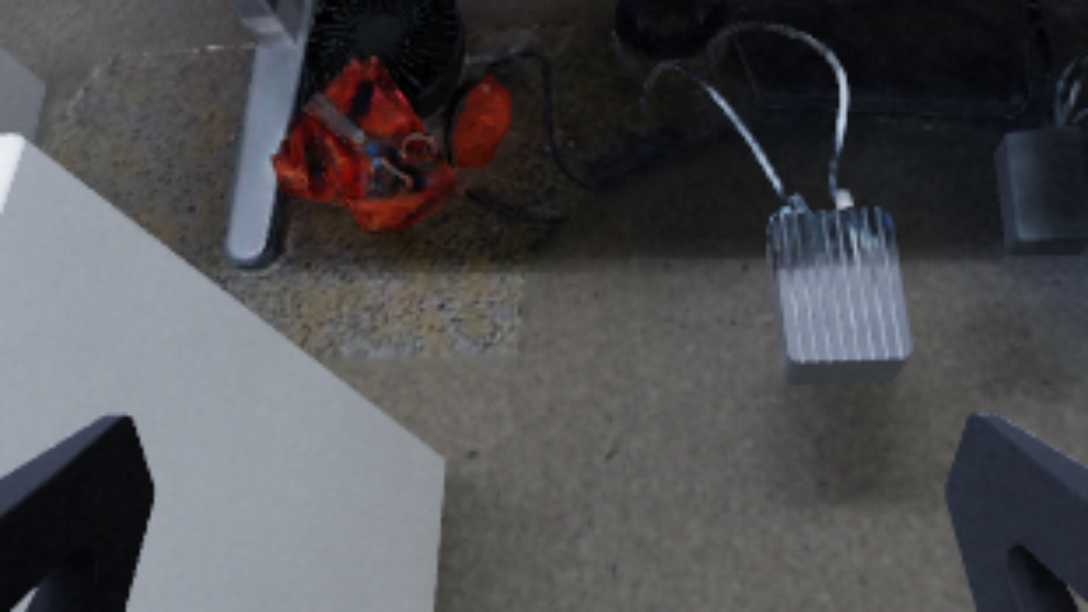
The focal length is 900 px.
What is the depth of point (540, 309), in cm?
102.7
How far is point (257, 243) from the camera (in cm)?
109.1
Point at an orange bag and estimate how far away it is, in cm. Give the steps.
Position in the image: (397, 159)
Endpoints: (311, 95), (400, 226)
Apparent size = √((400 − 311)² + (226 − 95)²) = 158 px
Real size ≈ 19.0 cm
Depth = focal length × real size / apparent size = 900 × 19.0 / 158 = 108.2 cm
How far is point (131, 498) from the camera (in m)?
0.107
